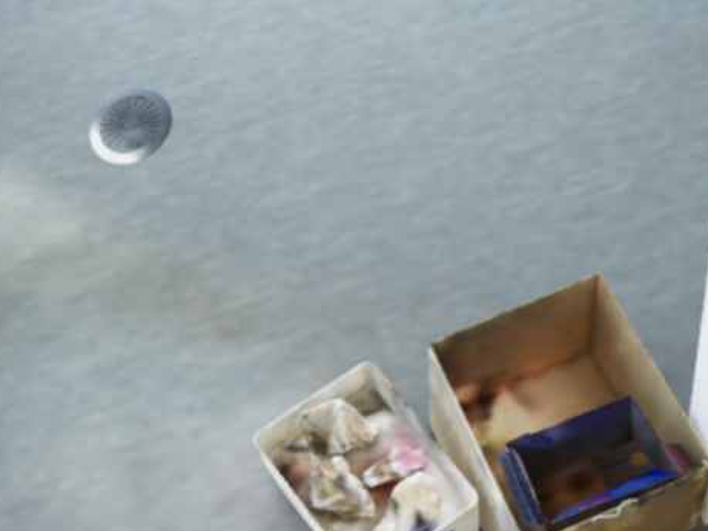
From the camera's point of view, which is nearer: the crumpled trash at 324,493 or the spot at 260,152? The crumpled trash at 324,493
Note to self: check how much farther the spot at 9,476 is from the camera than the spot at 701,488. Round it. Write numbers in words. Forty-four centimetres
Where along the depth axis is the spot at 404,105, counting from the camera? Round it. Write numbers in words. Three hundred twenty-one centimetres
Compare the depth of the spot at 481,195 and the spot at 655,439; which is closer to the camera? The spot at 655,439
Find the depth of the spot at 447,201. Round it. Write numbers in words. Three hundred two centimetres
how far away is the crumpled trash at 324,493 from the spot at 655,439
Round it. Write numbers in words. Sixty-two centimetres
